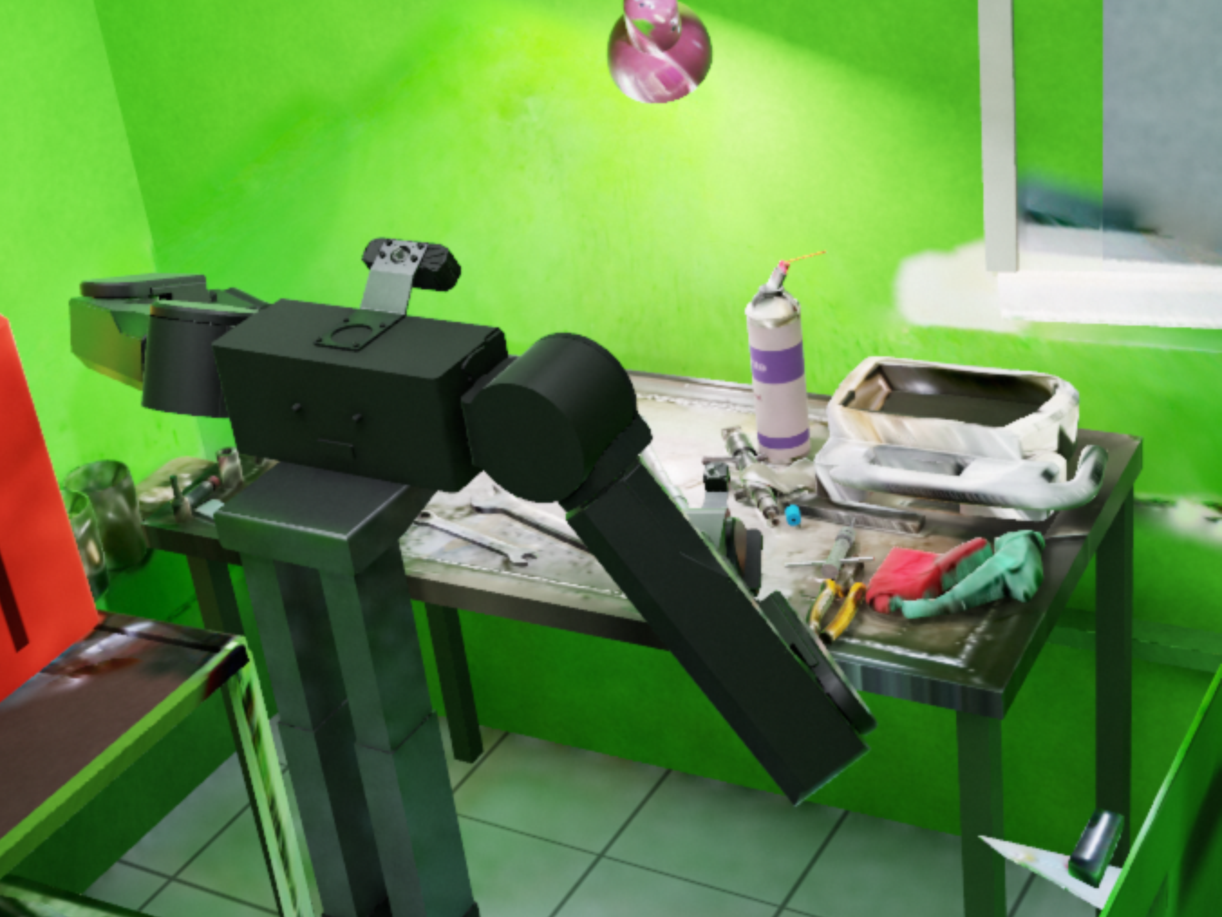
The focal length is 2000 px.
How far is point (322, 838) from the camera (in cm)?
201.3
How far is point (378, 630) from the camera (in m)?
1.840
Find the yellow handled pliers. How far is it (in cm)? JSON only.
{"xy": [852, 595], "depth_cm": 217.8}
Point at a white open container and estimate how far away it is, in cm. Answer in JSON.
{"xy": [893, 416], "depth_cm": 233.9}
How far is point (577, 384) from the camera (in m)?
1.733
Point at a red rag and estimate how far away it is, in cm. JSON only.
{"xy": [937, 572], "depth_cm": 217.9}
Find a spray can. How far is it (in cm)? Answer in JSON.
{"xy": [778, 373], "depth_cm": 242.5}
